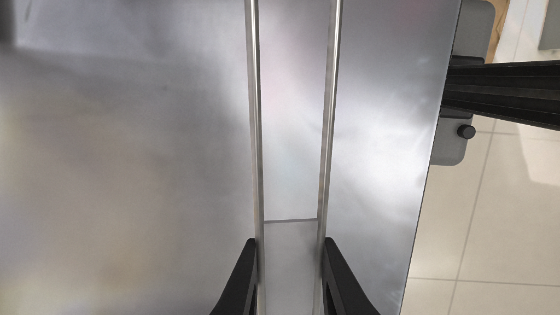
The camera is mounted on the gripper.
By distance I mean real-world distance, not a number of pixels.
Length of the straight line joining point x=262, y=292 and point x=340, y=311?
4 cm
Ranking point x=441, y=32 and point x=324, y=117 by distance from the camera, which comes out farther?
point x=441, y=32
For this image, determine the depth of point x=340, y=311.
9 cm
Point x=262, y=292 and point x=403, y=82: which one is nearer to the camera?
point x=262, y=292
For the log: distance between point x=441, y=32 and point x=265, y=222?
25 cm
Depth reading at point x=265, y=222?
11 cm
What depth does the camera see point x=267, y=239 at?
11 cm
How much is the distance from point x=267, y=239 to point x=403, y=82?
23 cm
